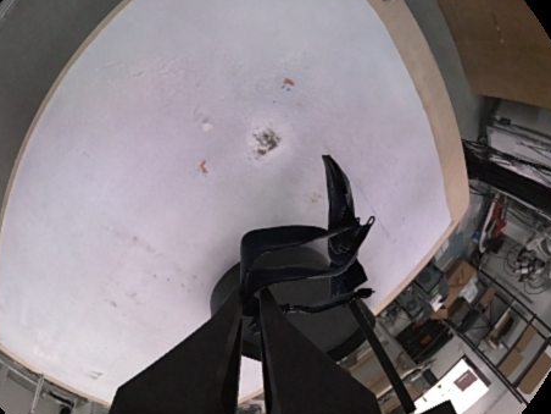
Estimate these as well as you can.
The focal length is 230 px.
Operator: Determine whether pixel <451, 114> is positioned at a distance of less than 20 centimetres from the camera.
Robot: no
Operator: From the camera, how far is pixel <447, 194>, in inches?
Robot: Roughly 13.0 inches from the viewpoint.
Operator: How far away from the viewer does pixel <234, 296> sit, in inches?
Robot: That's 3.3 inches.
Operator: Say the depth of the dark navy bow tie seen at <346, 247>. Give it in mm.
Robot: Maybe 110 millimetres.
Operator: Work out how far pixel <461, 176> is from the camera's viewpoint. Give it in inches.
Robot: Somewhere near 12.9 inches.
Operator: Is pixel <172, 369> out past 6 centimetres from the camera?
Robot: no
